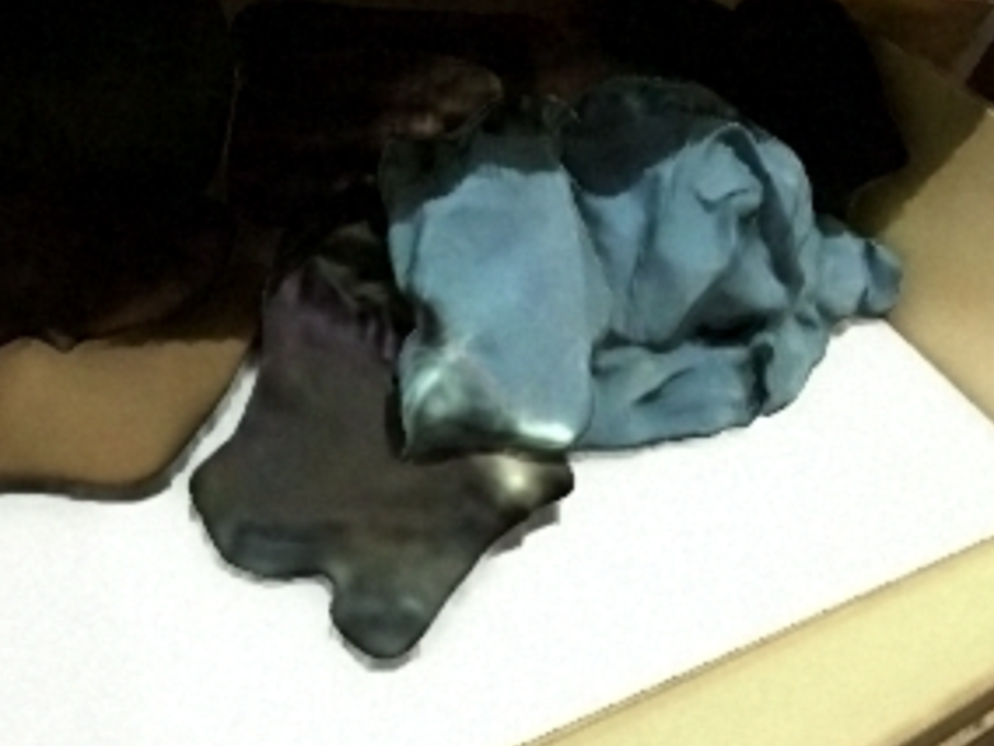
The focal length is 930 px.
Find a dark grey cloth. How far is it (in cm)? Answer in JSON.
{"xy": [355, 499], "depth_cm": 32.6}
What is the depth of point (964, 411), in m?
0.509
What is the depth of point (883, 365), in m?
0.521
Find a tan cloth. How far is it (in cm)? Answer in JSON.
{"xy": [71, 432], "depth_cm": 29.9}
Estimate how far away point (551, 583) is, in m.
0.338
